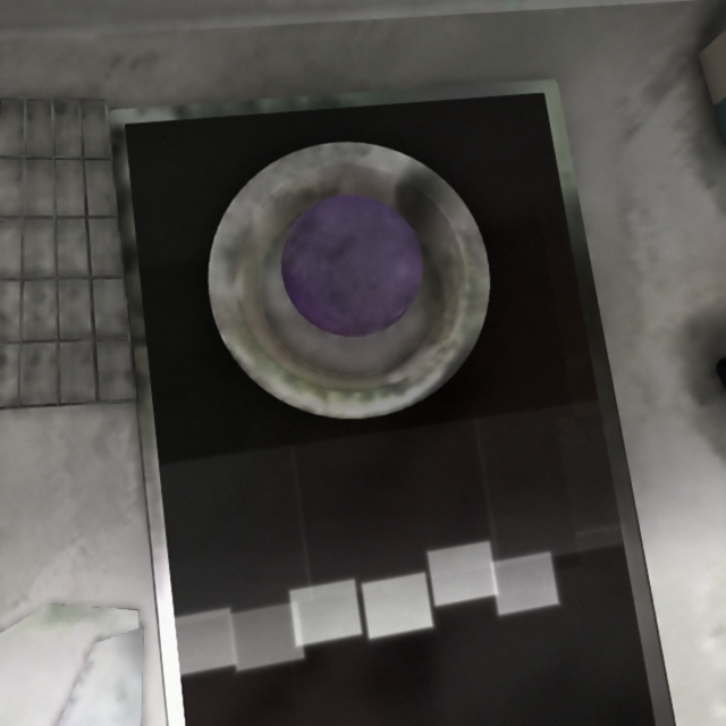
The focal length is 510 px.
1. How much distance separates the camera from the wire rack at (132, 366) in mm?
The distance from the camera to the wire rack at (132, 366) is 305 millimeters.
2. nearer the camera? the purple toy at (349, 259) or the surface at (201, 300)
Comparing the purple toy at (349, 259) with the surface at (201, 300), the nearer to the camera is the purple toy at (349, 259).
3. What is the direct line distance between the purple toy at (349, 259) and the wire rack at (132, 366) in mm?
The real-world distance between the purple toy at (349, 259) and the wire rack at (132, 366) is approximately 150 millimeters.
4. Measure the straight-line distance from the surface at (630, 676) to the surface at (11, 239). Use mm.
The vector from the surface at (630, 676) to the surface at (11, 239) has a length of 475 millimeters.
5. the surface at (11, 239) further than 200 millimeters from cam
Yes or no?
Yes
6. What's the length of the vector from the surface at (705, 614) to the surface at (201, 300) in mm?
The vector from the surface at (705, 614) to the surface at (201, 300) has a length of 386 millimeters.
